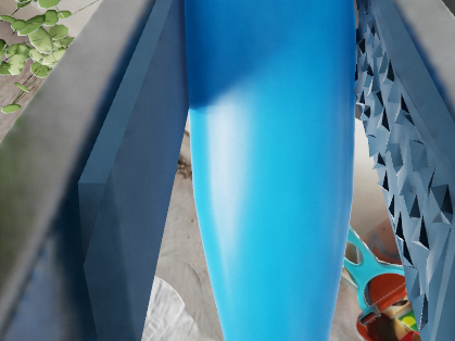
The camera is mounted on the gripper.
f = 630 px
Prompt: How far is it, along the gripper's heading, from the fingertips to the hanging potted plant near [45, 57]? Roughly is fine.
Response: 18 cm

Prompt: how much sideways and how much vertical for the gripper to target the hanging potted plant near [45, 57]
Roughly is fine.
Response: left: 10 cm / down: 8 cm

